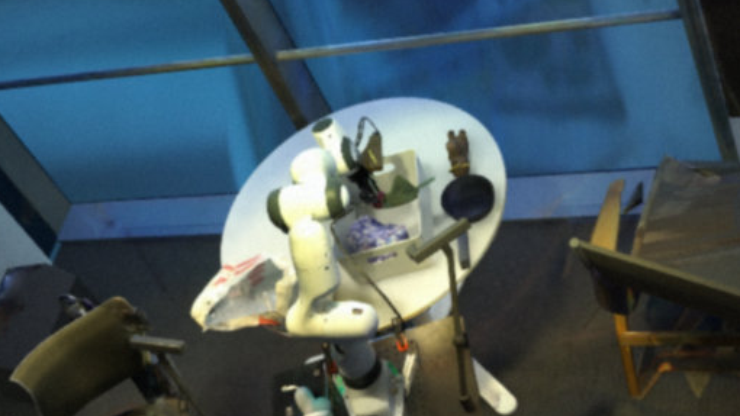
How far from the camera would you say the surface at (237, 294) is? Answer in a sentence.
The surface at (237, 294) sits 4.45 m from the camera.
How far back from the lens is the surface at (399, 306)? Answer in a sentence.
Looking through the camera, the surface at (399, 306) is about 4.24 m away.
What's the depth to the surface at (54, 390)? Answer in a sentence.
The surface at (54, 390) is at a depth of 4.15 m.
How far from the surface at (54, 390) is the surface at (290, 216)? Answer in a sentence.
The distance separating the surface at (290, 216) and the surface at (54, 390) is roughly 1.09 m.
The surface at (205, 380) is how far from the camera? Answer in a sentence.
The distance from the camera to the surface at (205, 380) comes out to 5.35 m.
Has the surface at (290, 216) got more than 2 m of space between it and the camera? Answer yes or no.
Yes
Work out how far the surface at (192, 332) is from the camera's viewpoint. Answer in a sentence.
The depth at the surface at (192, 332) is 5.54 m.
